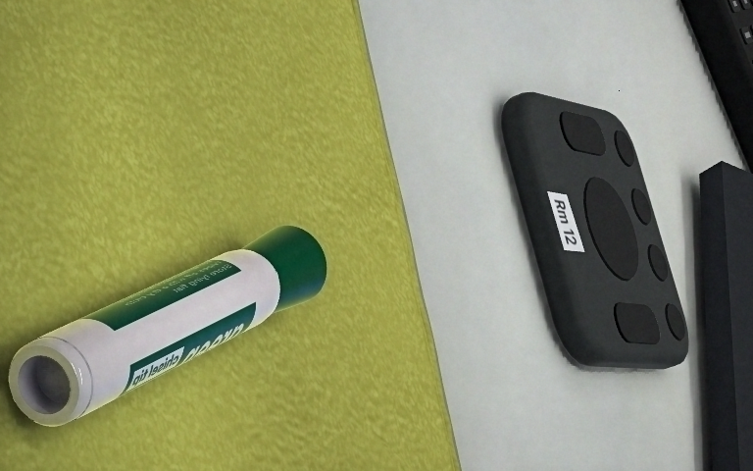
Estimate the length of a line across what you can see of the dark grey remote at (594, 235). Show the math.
Physical span: about 8.8 cm
Endpoints: (555, 97), (632, 367)
Span in pixels = sqrt((632 - 555)^2 + (367 - 97)^2) = 281 px
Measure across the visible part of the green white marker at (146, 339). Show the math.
Physical span: about 1.8 cm
Endpoints: (125, 297), (163, 373)
Span in pixels = sqrt((163 - 125)^2 + (373 - 297)^2) = 85 px
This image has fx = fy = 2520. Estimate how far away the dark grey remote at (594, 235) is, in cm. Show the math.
Depth = focal length * physical span / span in pixels = 2520 * 8.8 / 281 = 78.9 cm
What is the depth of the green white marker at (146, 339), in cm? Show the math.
Depth = focal length * physical span / span in pixels = 2520 * 1.8 / 85 = 53.4 cm
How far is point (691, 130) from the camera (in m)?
0.92
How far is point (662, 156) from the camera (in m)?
0.89
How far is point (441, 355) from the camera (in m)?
0.70
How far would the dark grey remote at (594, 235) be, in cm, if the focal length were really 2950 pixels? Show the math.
Depth = focal length * physical span / span in pixels = 2950 * 8.8 / 281 = 92.4 cm
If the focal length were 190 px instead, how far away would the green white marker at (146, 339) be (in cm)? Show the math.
Depth = focal length * physical span / span in pixels = 190 * 1.8 / 85 = 4.0 cm
